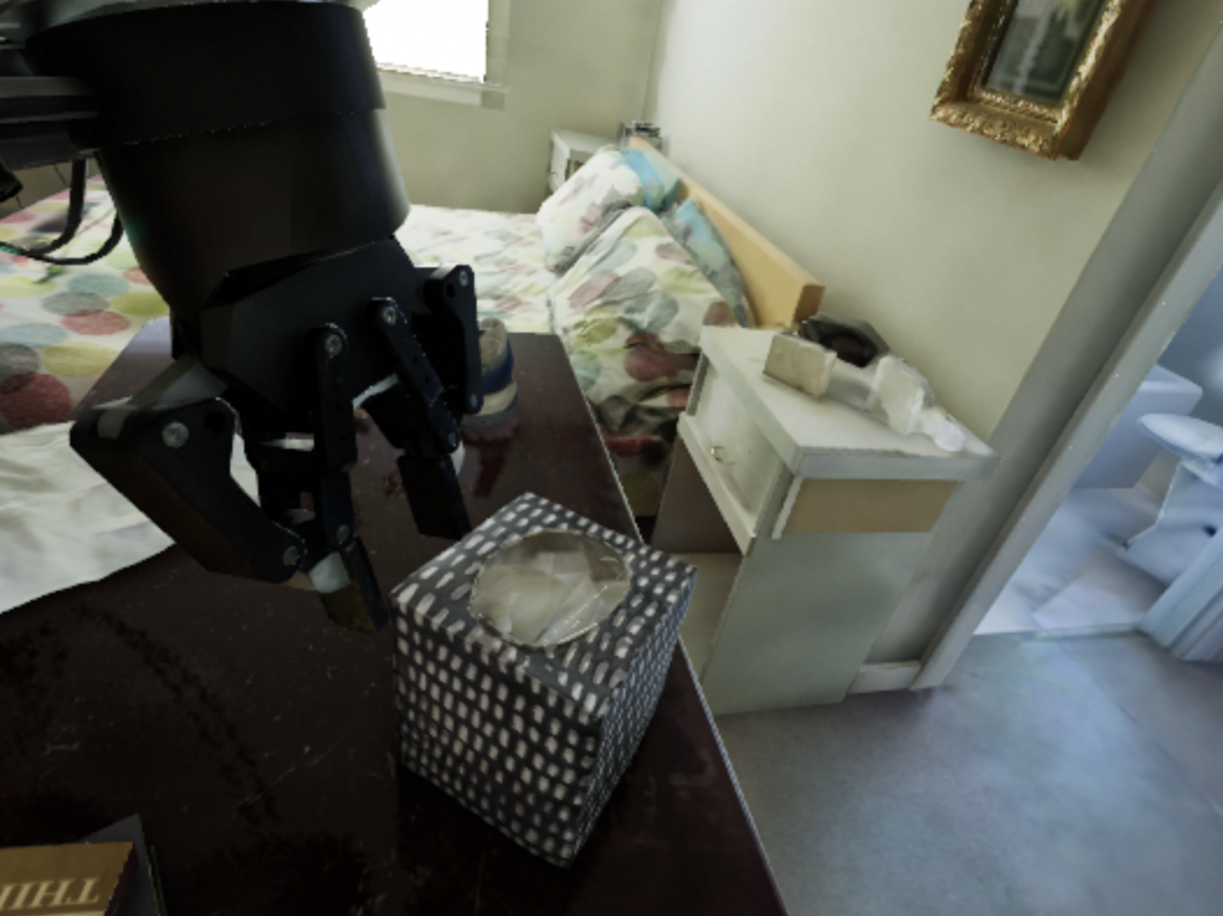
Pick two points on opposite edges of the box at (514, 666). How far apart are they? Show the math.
Physical size ≈ 16.6 cm
Edges: (455, 801), (582, 516)
Size in pixels = √((582 − 455)² + (801 − 516)²) = 312 px
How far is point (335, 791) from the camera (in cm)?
34.5
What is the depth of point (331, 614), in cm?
22.2
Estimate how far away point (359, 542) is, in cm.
20.6
